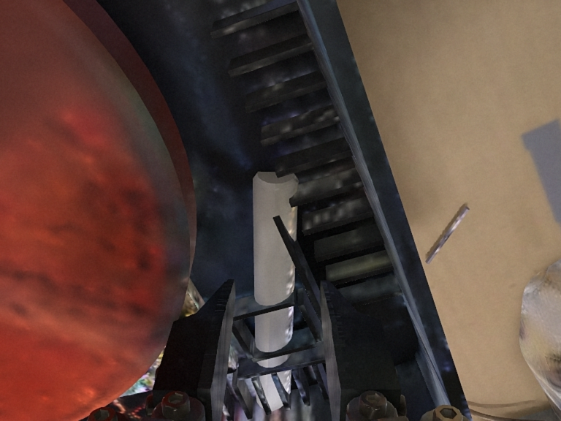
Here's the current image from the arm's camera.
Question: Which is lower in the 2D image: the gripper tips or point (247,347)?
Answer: point (247,347)

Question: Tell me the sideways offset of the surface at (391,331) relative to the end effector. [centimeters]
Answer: 3.9 cm right

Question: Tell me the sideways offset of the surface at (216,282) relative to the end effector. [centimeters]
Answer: 2.0 cm left

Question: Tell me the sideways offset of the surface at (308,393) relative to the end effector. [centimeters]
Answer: 1.1 cm right

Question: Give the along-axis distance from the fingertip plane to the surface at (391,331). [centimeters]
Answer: 1.2 cm

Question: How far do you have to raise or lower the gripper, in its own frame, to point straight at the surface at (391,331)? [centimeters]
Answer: 2.4 cm down

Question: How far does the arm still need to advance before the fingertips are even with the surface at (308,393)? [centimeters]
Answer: 1.4 cm

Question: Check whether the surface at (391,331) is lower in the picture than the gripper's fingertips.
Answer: yes

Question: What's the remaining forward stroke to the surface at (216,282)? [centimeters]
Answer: 0.8 cm

